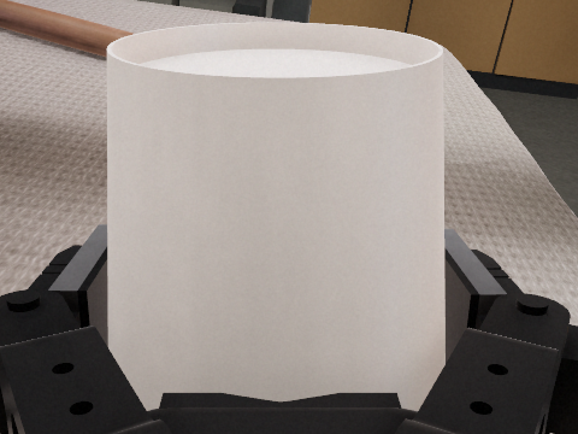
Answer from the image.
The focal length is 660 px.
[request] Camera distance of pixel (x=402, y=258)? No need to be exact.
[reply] 0.10 m
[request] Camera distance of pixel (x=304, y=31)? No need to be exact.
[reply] 0.13 m
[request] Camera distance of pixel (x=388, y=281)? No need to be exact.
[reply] 0.09 m
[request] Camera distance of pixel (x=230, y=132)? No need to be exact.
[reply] 0.08 m
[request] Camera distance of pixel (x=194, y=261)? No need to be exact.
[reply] 0.09 m
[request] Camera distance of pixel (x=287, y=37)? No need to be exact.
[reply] 0.13 m
